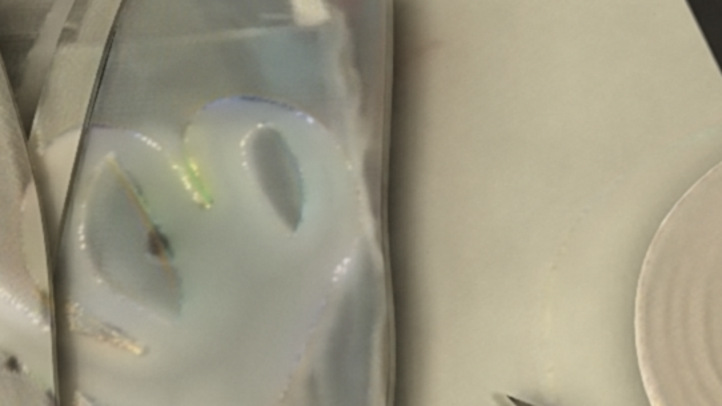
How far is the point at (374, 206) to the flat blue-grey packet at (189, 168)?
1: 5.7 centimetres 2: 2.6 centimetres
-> 1
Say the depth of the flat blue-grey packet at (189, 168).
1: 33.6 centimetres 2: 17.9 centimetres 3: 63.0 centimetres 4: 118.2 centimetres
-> 1
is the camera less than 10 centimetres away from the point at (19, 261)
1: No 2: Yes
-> 1
